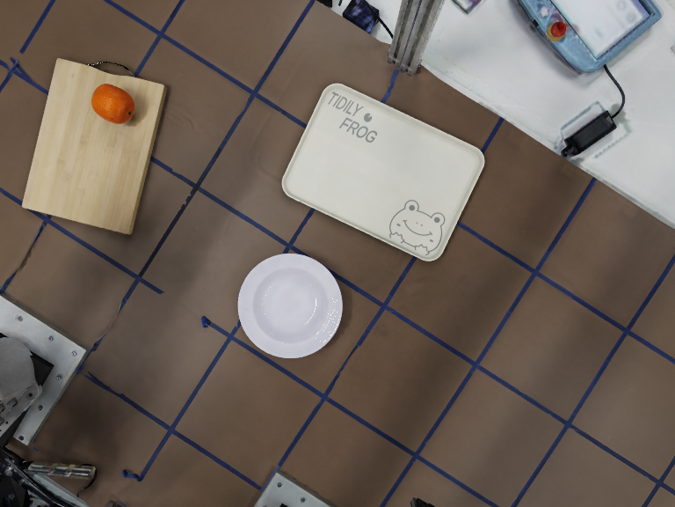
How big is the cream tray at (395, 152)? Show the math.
Physical size ≈ 38.2 cm
Edge pixels: (303, 134), (462, 210)
Apparent size = √((462 - 303)² + (210 - 134)²) = 176 px
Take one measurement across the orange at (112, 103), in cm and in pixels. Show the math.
Physical size ≈ 6.9 cm
Edge pixels: (105, 119), (120, 88)
Apparent size = √((120 - 105)² + (119 - 88)²) = 34 px
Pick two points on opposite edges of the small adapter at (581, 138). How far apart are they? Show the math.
Physical size ≈ 13.5 cm
Edge pixels: (561, 153), (611, 117)
Apparent size = √((611 - 561)² + (153 - 117)²) = 62 px
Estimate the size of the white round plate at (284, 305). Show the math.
Physical size ≈ 22.0 cm
Edge pixels: (290, 253), (290, 358)
Apparent size = 358 - 253 = 105 px
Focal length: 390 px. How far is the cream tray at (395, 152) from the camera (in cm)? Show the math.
Distance = focal length · physical size / apparent size = 390 · 38.2 / 176 = 84.6 cm
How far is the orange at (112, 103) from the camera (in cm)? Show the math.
Distance = focal length · physical size / apparent size = 390 · 6.9 / 34 = 79.1 cm
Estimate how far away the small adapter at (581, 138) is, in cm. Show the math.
Distance = focal length · physical size / apparent size = 390 · 13.5 / 62 = 84.9 cm
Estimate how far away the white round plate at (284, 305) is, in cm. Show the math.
Distance = focal length · physical size / apparent size = 390 · 22.0 / 105 = 81.7 cm
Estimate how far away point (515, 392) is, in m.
0.85
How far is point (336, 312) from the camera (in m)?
0.82
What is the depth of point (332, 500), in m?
0.86
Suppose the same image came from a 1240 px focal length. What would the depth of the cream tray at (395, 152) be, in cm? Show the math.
Distance = focal length · physical size / apparent size = 1240 · 38.2 / 176 = 269.1 cm
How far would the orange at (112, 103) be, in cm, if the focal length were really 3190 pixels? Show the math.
Distance = focal length · physical size / apparent size = 3190 · 6.9 / 34 = 647.4 cm
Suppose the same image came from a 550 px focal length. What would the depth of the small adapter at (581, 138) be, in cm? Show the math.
Distance = focal length · physical size / apparent size = 550 · 13.5 / 62 = 119.8 cm
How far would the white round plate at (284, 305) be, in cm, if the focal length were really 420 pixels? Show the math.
Distance = focal length · physical size / apparent size = 420 · 22.0 / 105 = 88.0 cm
